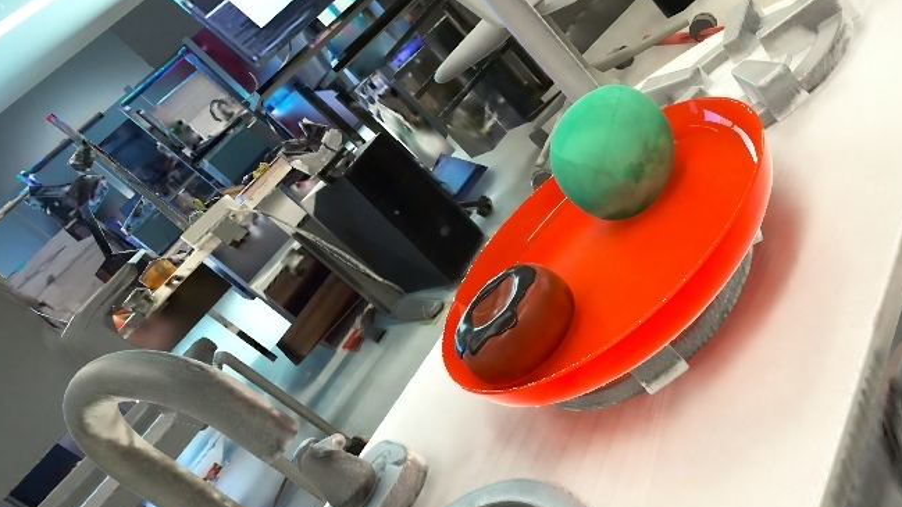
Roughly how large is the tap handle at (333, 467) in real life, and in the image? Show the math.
Physical size: about 4.5 cm
Edge pixels: (306, 439), (366, 501)
Size in the image = sqrt((366 - 306)^2 + (501 - 439)^2) = 86 px
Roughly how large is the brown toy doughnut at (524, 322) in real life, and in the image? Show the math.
Physical size: about 5.8 cm
Edge pixels: (468, 370), (561, 277)
Size in the image = sqrt((561 - 468)^2 + (370 - 277)^2) = 132 px
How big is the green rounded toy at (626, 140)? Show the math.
Physical size: about 6.1 cm
Edge pixels: (568, 198), (660, 107)
Size in the image = sqrt((660 - 568)^2 + (198 - 107)^2) = 129 px
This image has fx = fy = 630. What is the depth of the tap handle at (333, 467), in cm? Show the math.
Distance = focal length * physical size / size in the image = 630 * 4.5 / 86 = 33.0 cm
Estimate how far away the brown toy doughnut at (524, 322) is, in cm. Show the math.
Distance = focal length * physical size / size in the image = 630 * 5.8 / 132 = 27.7 cm
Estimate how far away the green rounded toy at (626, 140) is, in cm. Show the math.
Distance = focal length * physical size / size in the image = 630 * 6.1 / 129 = 29.8 cm
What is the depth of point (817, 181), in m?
0.275
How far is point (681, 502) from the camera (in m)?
0.208
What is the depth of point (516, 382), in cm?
28.0
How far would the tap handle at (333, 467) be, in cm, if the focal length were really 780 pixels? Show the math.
Distance = focal length * physical size / size in the image = 780 * 4.5 / 86 = 40.8 cm
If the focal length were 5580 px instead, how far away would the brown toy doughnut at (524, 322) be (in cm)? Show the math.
Distance = focal length * physical size / size in the image = 5580 * 5.8 / 132 = 245.2 cm
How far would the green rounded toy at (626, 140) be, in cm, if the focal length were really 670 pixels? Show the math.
Distance = focal length * physical size / size in the image = 670 * 6.1 / 129 = 31.7 cm
